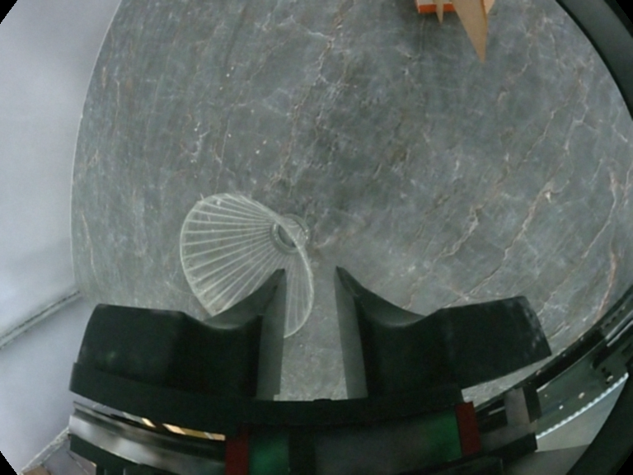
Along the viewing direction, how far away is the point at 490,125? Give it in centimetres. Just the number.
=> 14
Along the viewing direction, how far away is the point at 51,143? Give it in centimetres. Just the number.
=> 28
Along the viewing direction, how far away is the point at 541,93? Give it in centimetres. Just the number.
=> 12
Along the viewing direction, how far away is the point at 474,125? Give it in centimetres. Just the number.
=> 14
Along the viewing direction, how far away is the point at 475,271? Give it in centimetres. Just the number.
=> 18
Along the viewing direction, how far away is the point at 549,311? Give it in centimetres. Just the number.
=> 16
